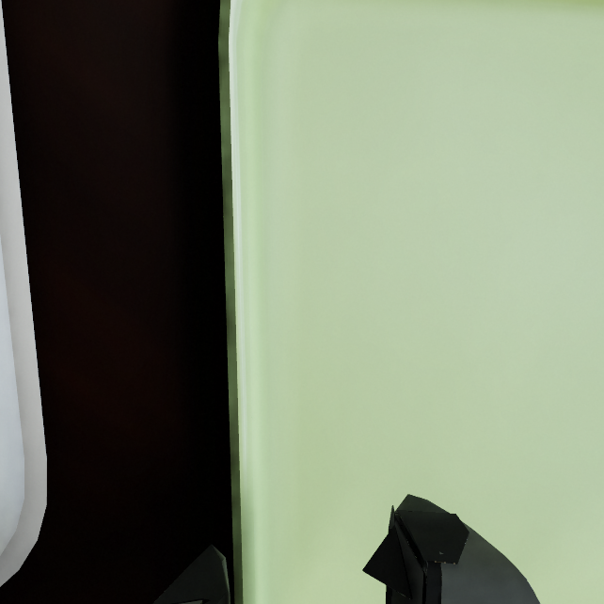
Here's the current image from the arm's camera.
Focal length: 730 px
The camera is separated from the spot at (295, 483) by 20.0 cm.
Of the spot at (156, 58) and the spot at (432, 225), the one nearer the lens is the spot at (156, 58).
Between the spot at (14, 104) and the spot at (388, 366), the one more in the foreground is the spot at (14, 104).
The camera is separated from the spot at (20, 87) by 15.3 cm.
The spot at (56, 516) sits 17.4 cm from the camera.
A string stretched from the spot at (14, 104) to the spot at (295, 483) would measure 11.7 cm.
